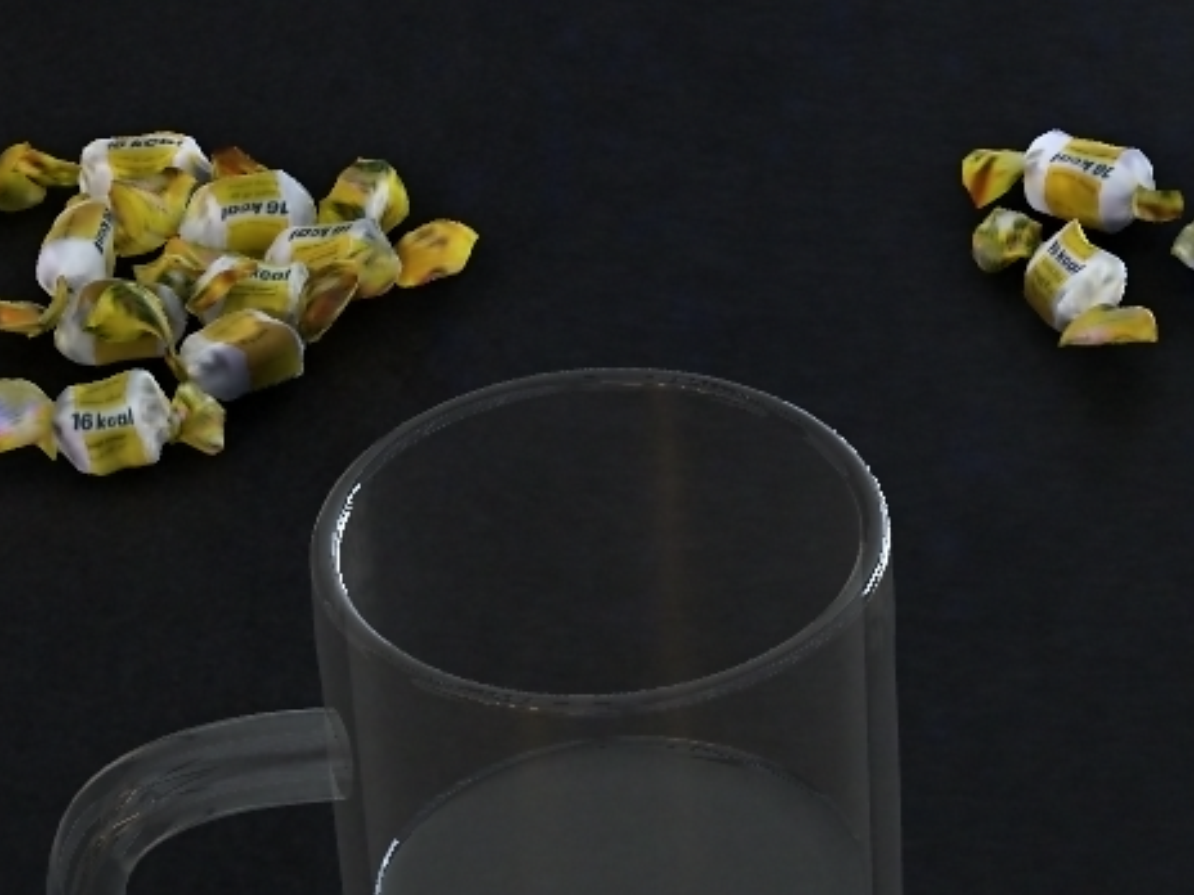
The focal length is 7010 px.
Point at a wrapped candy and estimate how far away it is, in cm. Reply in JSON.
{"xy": [1118, 196], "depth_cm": 136.5}
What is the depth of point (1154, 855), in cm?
121.8
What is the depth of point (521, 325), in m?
1.36
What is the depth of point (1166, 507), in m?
1.30
